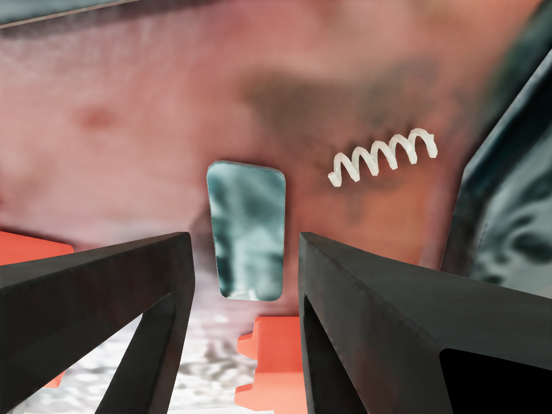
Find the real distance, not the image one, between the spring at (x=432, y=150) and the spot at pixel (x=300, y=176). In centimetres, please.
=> Close to 2.6 centimetres.
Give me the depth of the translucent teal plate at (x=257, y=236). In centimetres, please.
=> Depth: 7.5 centimetres.
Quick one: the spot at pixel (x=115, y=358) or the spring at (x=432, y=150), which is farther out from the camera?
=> Farther: the spot at pixel (x=115, y=358)
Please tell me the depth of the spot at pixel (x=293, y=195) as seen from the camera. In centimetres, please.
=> The depth is 7.3 centimetres.
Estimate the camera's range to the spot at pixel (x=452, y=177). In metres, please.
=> Depth: 0.073 metres.
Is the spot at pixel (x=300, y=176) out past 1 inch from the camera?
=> yes
